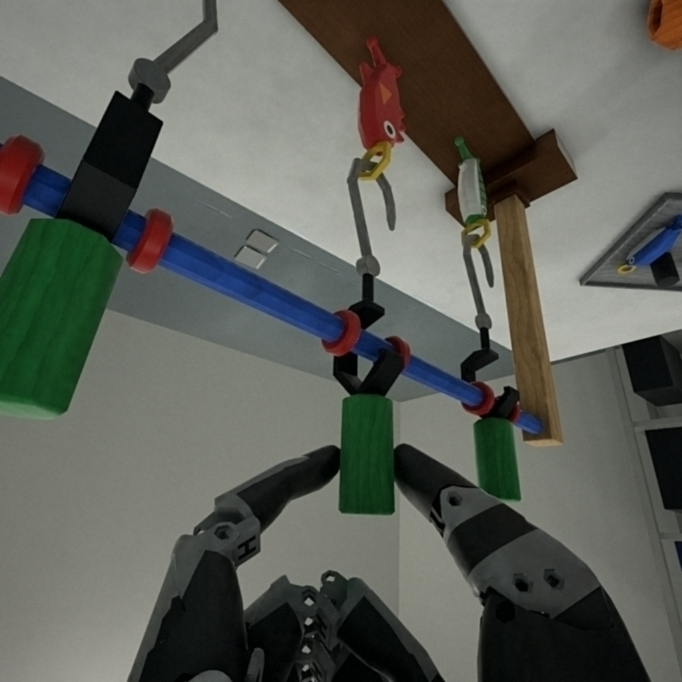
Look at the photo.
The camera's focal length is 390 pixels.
(1) Estimate the camera's range to the mackerel at pixel x=471, y=192.
(1) 229mm
(2) 1039mm
(3) 380mm
(4) 628mm
Solution: (1)
(2) Depth check: which is nearer the camera, the redfish at pixel x=385, y=112 or the green handle at pixel x=373, y=428?
(1) the redfish
(2) the green handle
Solution: (2)
(3) Estimate the distance between the camera and pixel x=561, y=67.
(1) 149mm
(2) 227mm
Solution: (2)
(4) Tell me the distance between the camera and the sardine at pixel x=643, y=248.
(1) 170mm
(2) 342mm
Solution: (2)
